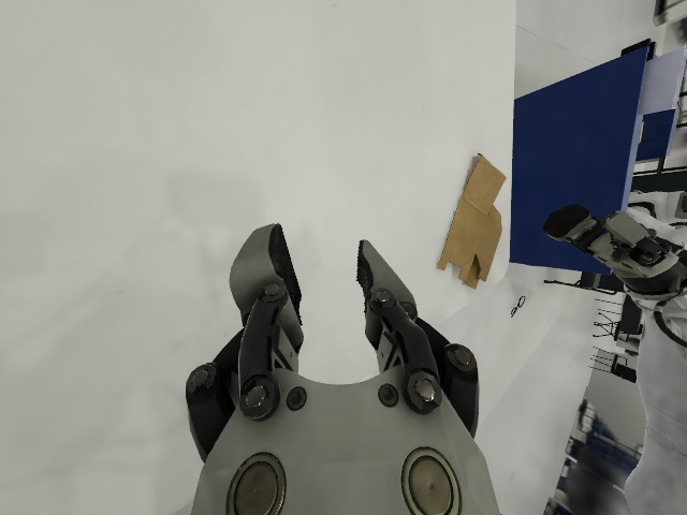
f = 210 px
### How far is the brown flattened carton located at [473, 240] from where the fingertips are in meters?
~0.374 meters

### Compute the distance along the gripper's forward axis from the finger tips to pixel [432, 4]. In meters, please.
~0.359 meters

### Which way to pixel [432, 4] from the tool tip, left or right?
Right

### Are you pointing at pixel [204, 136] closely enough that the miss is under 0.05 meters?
No

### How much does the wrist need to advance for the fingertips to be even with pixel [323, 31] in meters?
~0.226 meters

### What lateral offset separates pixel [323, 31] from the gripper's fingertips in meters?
Left by 0.004 meters

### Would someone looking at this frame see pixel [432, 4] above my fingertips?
Yes

